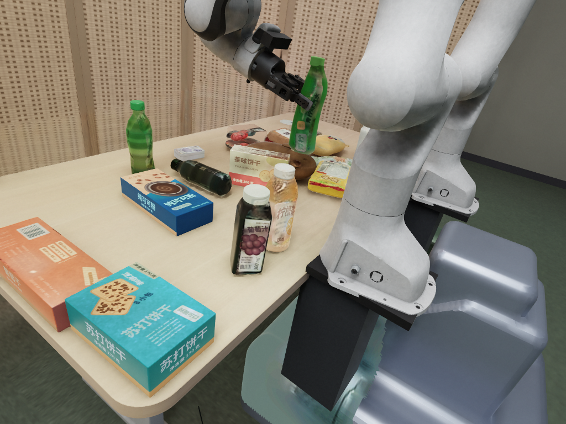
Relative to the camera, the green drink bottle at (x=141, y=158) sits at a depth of 83.2 cm.
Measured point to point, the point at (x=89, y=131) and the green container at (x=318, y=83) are 140.5 cm apart.
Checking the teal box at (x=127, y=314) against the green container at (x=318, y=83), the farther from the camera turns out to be the green container.
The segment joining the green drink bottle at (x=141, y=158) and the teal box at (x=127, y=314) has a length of 49.6 cm.
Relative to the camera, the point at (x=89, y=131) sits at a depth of 169.4 cm.
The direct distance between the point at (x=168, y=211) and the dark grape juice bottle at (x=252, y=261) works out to 20.6 cm.
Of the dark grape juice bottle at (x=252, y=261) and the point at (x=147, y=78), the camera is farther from the point at (x=147, y=78).
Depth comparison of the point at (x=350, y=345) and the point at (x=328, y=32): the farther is the point at (x=328, y=32).
